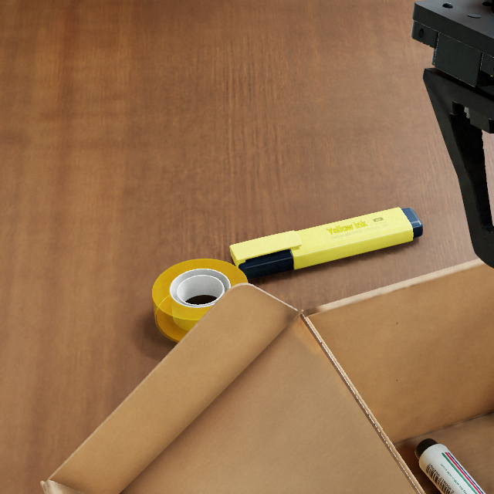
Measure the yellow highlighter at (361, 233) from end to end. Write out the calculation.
Physical size ≈ 8.1 cm
Opposite edges: (291, 251), (420, 220)
Size in pixels = √((420 − 291)² + (251 − 220)²) = 133 px
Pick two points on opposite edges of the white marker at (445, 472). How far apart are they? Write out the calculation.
Physical size ≈ 1.6 cm
Opposite edges: (433, 483), (459, 462)
Size in pixels = √((459 − 433)² + (483 − 462)²) = 33 px
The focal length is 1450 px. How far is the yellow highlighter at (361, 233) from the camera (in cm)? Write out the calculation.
Distance from the camera = focal length × physical size / size in pixels = 1450 × 8.1 / 133 = 88.3 cm
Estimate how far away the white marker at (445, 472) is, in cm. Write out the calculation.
Distance from the camera = focal length × physical size / size in pixels = 1450 × 1.6 / 33 = 70.3 cm
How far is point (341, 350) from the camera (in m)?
0.68
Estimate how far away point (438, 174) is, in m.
0.92
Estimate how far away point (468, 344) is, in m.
0.71
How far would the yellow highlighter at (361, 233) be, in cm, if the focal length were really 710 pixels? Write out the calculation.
Distance from the camera = focal length × physical size / size in pixels = 710 × 8.1 / 133 = 43.2 cm
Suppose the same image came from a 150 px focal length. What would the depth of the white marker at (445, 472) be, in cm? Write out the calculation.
Distance from the camera = focal length × physical size / size in pixels = 150 × 1.6 / 33 = 7.3 cm
